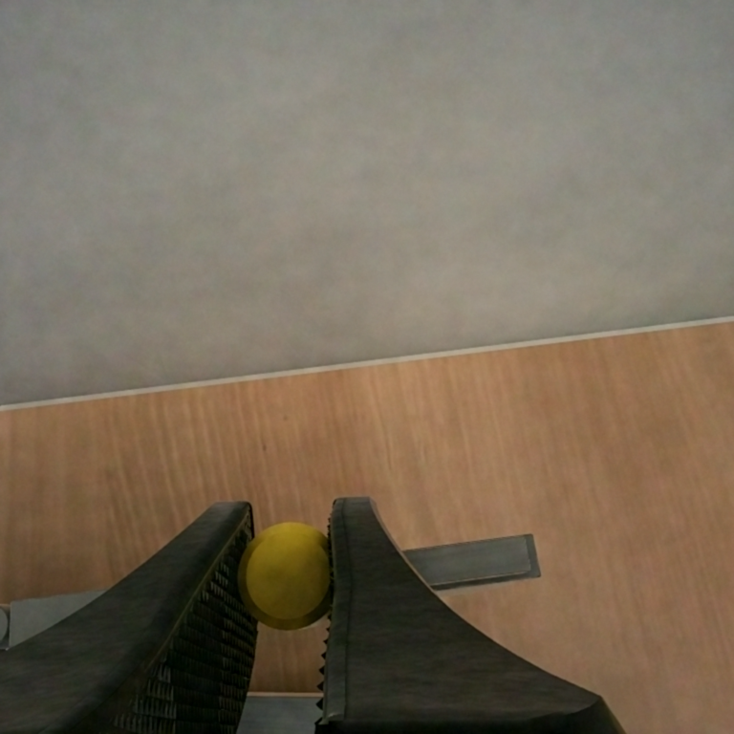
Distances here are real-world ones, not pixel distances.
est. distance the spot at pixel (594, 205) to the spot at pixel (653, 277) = 6 cm
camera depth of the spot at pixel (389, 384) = 27 cm
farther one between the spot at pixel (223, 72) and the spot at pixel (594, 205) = The spot at pixel (594, 205)
